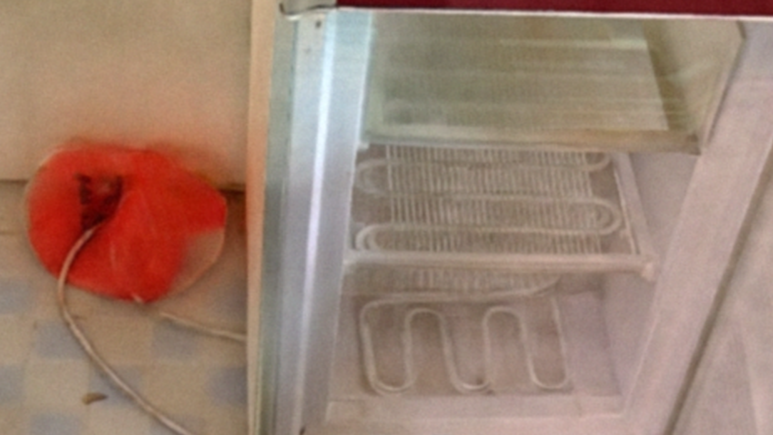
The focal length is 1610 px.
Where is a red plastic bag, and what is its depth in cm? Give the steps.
Pixel: (153, 260)
Endpoints: (23, 225), (223, 231)
Size in the image = sqrt((223 - 23)^2 + (231 - 225)^2) = 200 px
Actual size ≈ 27.2 cm
Distance = focal length * actual size / size in the image = 1610 * 27.2 / 200 = 219.0 cm
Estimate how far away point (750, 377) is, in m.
1.516
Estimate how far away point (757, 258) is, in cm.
152.3
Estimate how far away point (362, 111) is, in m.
1.556
